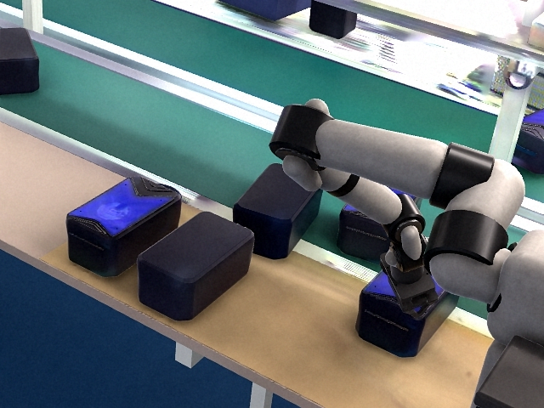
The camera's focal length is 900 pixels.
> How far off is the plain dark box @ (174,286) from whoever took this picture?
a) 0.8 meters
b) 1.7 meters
b
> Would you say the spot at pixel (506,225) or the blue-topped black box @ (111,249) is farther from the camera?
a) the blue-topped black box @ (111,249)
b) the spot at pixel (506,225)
a
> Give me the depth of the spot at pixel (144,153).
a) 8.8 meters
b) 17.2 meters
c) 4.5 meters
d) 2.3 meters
d
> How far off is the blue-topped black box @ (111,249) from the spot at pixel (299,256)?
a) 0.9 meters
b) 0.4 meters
b
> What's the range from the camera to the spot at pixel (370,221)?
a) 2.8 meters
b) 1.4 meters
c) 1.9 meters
c
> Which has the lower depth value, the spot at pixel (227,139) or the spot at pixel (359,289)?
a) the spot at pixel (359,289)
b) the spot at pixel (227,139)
a
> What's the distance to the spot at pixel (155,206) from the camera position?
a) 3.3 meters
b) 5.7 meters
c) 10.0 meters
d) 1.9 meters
d
